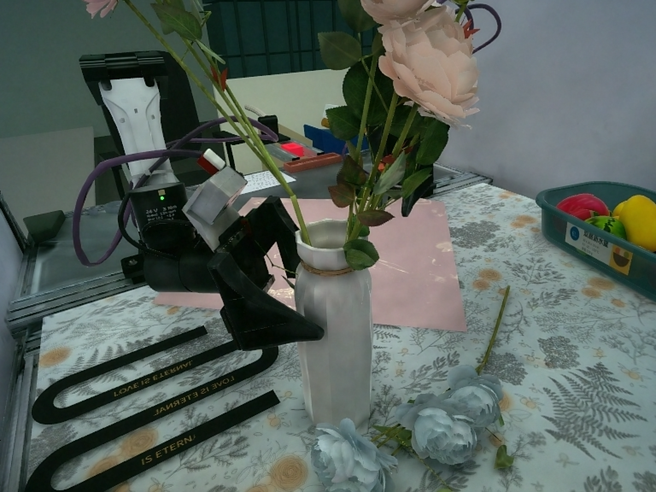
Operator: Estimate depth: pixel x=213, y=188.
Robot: Approximately 33.4 cm.
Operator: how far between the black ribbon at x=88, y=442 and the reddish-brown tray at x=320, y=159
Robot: Approximately 106.8 cm.
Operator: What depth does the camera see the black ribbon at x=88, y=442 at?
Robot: Approximately 45.0 cm.
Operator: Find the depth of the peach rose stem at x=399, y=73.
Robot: Approximately 20.9 cm.
